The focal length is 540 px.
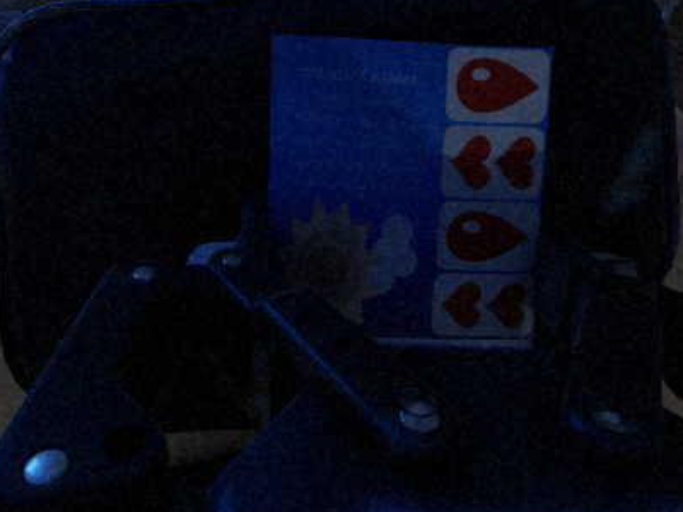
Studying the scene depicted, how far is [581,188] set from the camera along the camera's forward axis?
185mm

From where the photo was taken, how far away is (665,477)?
0.273 ft

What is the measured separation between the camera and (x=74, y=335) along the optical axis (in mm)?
92

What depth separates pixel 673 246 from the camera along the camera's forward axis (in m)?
0.20

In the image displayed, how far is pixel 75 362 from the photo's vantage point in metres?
0.09

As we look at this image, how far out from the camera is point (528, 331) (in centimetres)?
15.9

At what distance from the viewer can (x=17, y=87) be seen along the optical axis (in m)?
0.15

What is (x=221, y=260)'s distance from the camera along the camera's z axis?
0.12 metres
